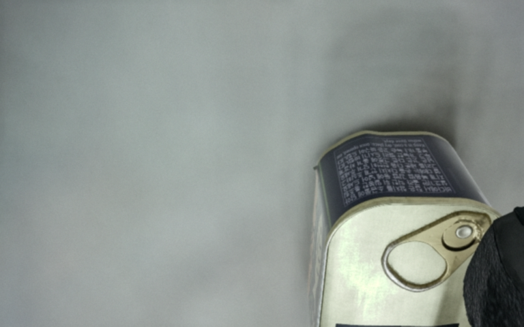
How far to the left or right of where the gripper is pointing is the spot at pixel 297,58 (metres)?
0.022m to the right.
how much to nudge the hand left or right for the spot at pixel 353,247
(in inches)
1.5in to the right.
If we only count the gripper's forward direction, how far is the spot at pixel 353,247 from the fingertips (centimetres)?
About 4.2cm.
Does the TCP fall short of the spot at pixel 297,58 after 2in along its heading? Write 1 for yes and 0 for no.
1
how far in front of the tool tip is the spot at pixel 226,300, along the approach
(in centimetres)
About 7.9cm.
